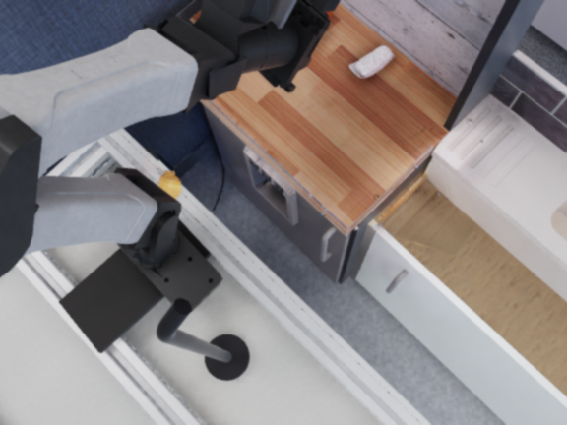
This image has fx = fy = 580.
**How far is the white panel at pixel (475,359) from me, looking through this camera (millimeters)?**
1006mm

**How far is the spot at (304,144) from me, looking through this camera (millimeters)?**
820mm

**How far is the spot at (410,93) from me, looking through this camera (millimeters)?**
836mm

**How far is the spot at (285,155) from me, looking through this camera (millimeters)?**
816mm

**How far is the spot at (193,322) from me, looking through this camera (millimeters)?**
799mm

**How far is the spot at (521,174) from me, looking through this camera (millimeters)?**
794mm

